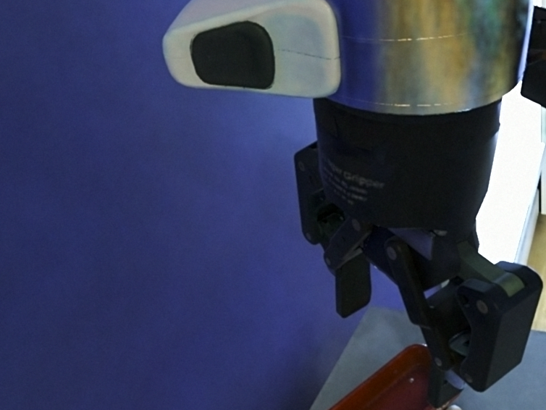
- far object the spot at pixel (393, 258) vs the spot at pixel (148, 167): the spot at pixel (148, 167)
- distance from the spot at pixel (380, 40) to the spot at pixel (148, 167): 18 cm
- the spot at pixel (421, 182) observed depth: 22 cm
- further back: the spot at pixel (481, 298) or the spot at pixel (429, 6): the spot at pixel (481, 298)
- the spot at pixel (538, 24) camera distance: 21 cm
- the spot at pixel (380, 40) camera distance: 18 cm
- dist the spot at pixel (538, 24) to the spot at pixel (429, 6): 6 cm
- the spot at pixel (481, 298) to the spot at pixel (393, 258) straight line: 5 cm
